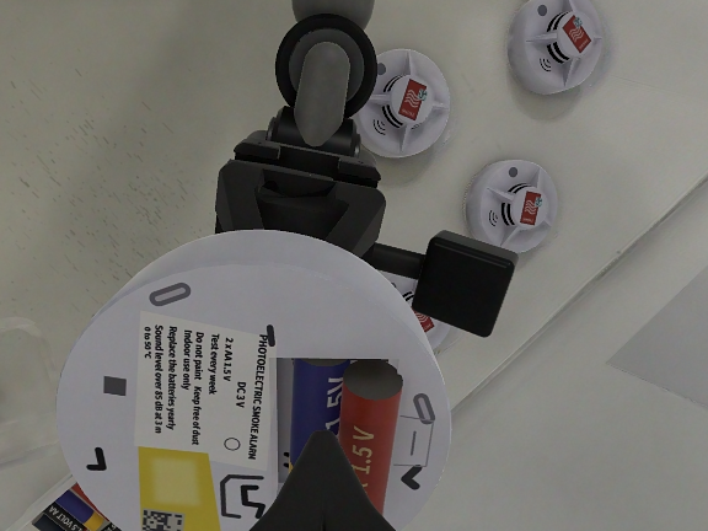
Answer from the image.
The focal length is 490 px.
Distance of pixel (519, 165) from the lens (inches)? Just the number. 19.8
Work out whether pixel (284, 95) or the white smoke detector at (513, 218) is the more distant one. white smoke detector at (513, 218)
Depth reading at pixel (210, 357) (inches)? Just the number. 4.3
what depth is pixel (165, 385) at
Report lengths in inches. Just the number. 4.4
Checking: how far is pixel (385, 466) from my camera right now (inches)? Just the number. 4.6
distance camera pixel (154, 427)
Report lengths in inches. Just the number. 4.6
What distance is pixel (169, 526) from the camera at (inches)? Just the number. 5.1
